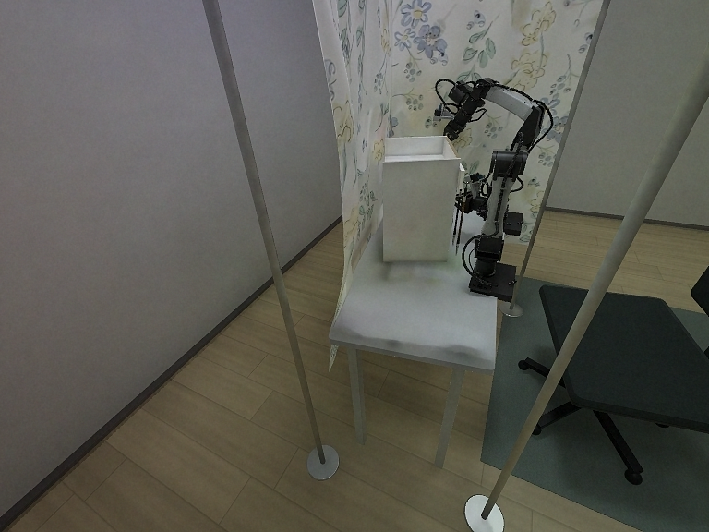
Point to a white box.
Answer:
(427, 175)

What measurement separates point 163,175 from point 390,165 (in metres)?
1.106

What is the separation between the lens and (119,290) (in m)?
1.397

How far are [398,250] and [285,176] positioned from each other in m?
1.380

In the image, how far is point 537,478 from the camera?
1.231 metres

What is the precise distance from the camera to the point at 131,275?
1430mm

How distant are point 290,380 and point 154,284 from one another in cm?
83.3

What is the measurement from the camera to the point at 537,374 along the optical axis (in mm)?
1608

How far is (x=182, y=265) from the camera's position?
65.09 inches

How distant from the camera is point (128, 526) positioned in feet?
3.876

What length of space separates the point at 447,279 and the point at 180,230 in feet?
4.368

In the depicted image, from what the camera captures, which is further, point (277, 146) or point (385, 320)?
point (277, 146)

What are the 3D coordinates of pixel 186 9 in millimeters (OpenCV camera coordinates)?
(-750, -1140, 1395)

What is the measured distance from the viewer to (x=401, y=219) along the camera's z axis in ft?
3.661

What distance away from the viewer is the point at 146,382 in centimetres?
161.1

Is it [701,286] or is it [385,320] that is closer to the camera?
[385,320]

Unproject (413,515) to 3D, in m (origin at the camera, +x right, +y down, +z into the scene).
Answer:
(0.217, 0.925, 1.161)
